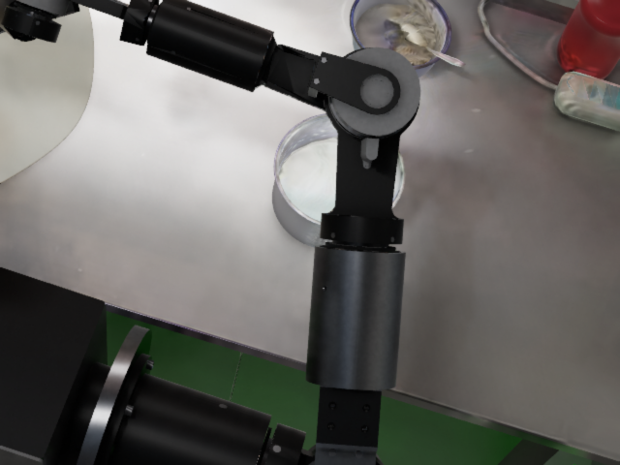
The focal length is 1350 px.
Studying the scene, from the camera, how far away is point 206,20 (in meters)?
1.277

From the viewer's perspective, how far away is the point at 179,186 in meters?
1.692

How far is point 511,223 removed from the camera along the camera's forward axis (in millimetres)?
1731

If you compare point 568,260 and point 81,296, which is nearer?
point 81,296

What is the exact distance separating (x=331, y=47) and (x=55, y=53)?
365 millimetres

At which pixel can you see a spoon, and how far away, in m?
(415, 37), 1.792 m

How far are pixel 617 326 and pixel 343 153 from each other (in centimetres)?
59.9

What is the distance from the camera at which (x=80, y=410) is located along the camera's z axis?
1285 millimetres

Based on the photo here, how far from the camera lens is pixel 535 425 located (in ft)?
5.315

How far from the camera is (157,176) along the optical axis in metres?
1.694

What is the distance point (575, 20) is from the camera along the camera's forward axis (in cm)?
176.0

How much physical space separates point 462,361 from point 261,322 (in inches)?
9.87

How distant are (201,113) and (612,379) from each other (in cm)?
61.8

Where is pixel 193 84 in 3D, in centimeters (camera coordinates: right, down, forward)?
(-15.2, -19.3, 175.6)

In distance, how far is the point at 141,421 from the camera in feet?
4.208

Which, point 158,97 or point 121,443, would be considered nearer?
point 121,443

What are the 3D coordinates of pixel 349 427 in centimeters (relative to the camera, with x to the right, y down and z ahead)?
(3.6, 17.9, 123.6)

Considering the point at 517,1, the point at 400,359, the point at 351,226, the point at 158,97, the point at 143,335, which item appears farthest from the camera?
the point at 517,1
